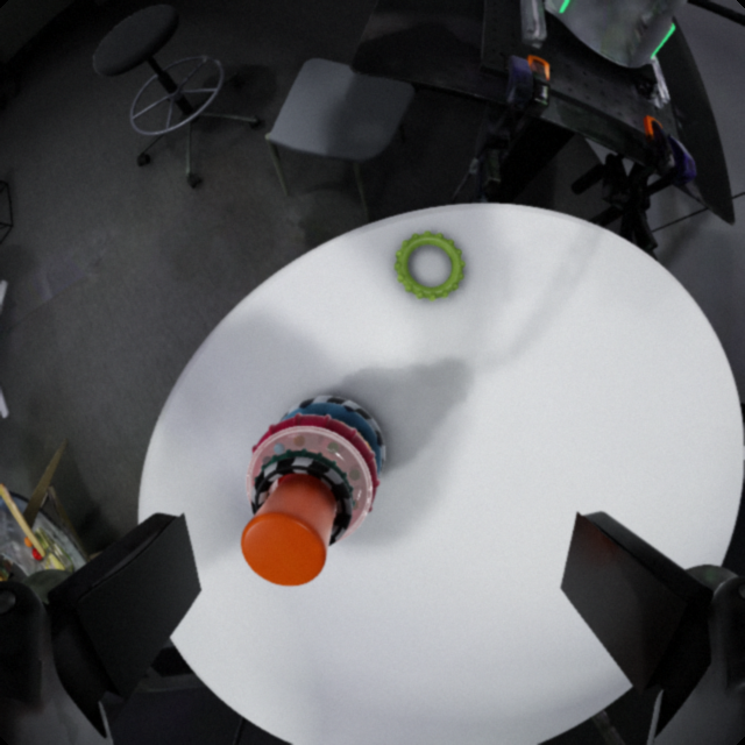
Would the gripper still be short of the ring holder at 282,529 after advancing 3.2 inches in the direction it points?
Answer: Nope.
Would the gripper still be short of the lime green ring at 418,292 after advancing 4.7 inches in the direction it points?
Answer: Yep.
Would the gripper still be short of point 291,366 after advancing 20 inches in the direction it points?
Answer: Nope.
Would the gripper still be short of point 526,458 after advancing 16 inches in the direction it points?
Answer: Nope.
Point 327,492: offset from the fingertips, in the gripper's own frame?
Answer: Left by 2.7 centimeters, down by 3.6 centimeters, forward by 11.3 centimeters.
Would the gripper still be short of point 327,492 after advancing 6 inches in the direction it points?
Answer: Nope.
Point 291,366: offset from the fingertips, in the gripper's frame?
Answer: Left by 7.8 centimeters, up by 3.0 centimeters, forward by 25.5 centimeters.
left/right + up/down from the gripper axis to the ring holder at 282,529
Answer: Left by 4.1 centimeters, down by 3.3 centimeters.
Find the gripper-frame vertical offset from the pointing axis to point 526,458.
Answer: Down by 6.4 centimeters.
